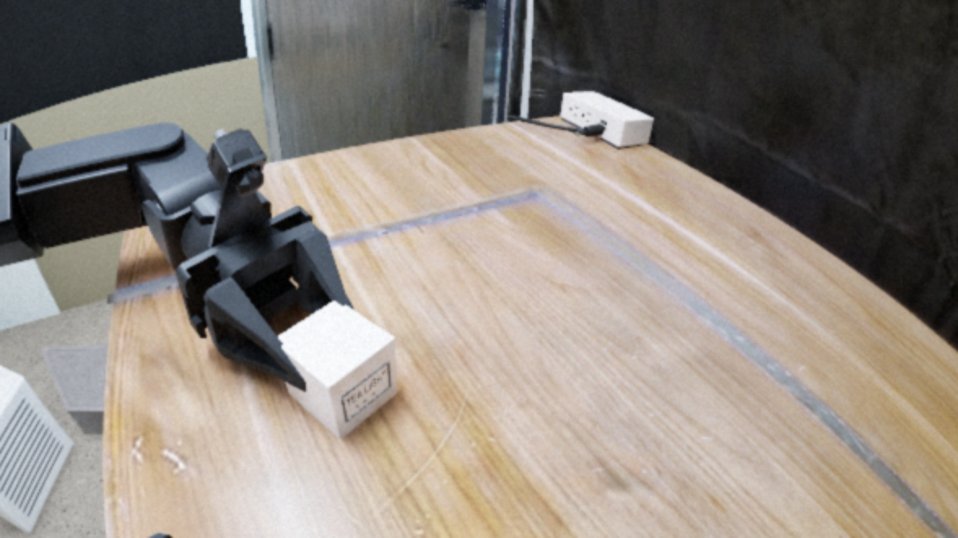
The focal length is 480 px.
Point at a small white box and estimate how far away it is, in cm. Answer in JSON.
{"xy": [350, 371], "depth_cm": 24.7}
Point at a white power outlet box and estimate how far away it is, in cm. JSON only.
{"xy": [631, 130], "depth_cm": 63.8}
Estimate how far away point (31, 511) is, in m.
0.843
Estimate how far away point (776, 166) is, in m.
0.480
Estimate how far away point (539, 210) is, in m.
0.495
